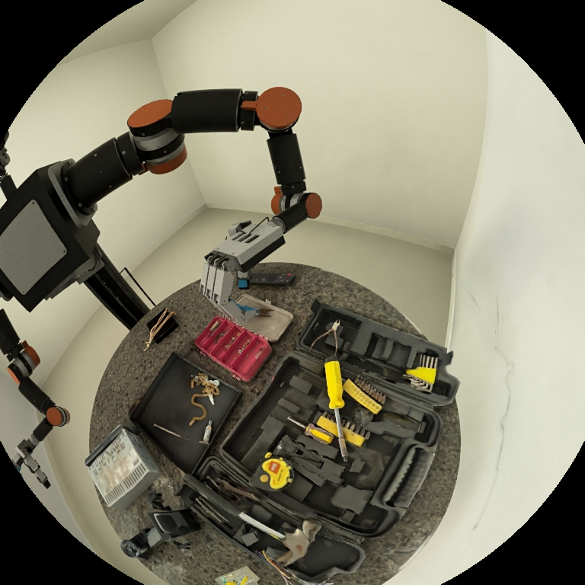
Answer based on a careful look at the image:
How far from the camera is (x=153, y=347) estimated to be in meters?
0.558

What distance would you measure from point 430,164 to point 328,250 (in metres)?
1.093

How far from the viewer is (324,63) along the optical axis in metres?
0.998

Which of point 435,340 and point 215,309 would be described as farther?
point 435,340

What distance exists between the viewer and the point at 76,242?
1.193ft

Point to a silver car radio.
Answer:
[126, 472]

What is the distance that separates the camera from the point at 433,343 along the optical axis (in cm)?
41.7

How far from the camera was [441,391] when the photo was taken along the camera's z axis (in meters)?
0.364

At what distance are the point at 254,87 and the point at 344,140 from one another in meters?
0.936

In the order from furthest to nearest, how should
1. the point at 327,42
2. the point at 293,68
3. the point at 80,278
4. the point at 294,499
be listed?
the point at 293,68
the point at 327,42
the point at 80,278
the point at 294,499

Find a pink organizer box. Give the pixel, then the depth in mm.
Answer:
(260, 333), 522 mm

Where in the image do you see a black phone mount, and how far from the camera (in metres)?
(175,519), 0.225 metres

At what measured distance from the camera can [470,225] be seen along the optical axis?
1172 millimetres

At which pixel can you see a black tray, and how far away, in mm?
[165,404], 439 mm

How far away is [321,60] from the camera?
0.987m

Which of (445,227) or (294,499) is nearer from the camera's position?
(294,499)

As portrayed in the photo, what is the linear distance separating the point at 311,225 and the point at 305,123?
985 millimetres

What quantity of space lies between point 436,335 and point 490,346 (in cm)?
66.6

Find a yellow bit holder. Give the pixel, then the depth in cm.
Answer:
(349, 435), 32.8 cm

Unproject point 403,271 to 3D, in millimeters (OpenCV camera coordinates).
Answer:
(845, -160, 1577)

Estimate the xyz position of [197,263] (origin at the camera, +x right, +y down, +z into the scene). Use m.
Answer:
(-0.923, -0.285, 2.054)

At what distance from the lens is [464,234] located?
1.320 metres
